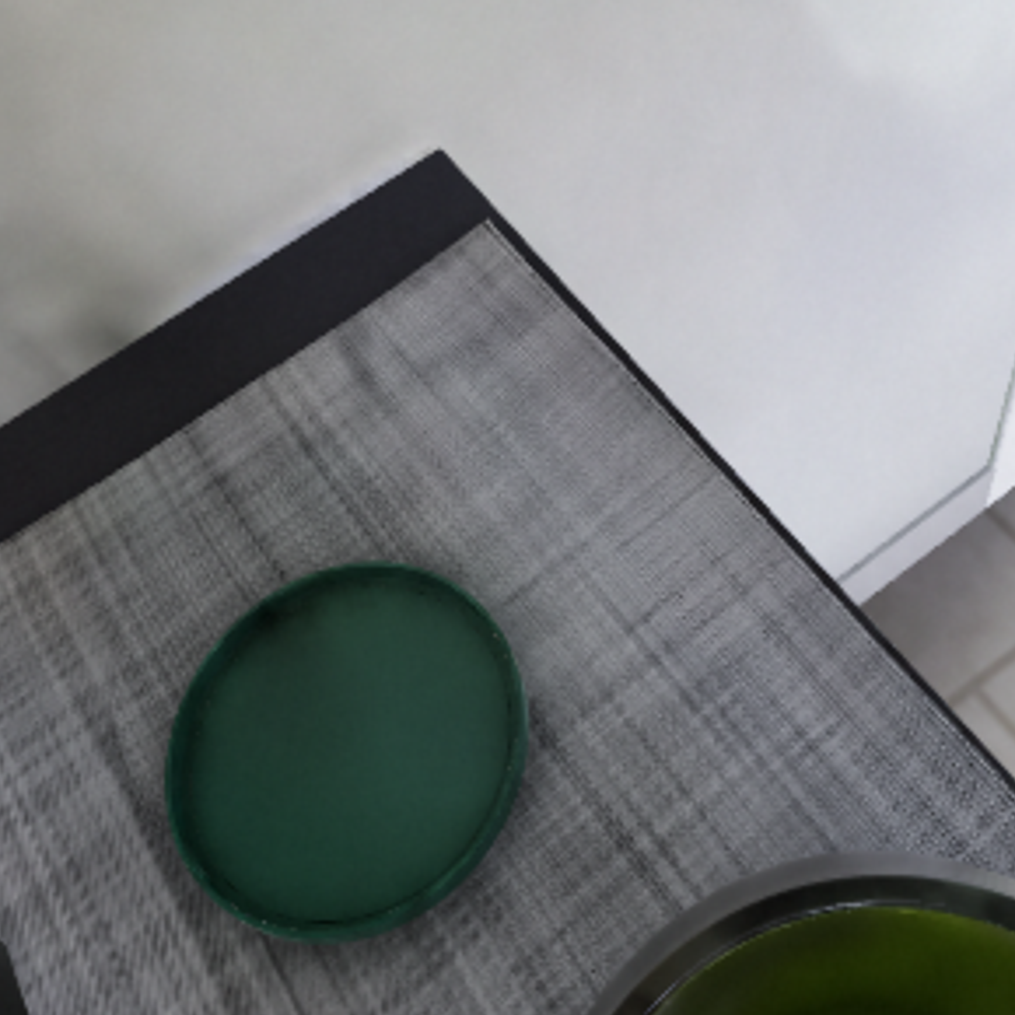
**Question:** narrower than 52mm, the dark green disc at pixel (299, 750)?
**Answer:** no

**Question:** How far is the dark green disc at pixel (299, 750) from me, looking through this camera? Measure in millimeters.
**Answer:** 271mm, roughly.

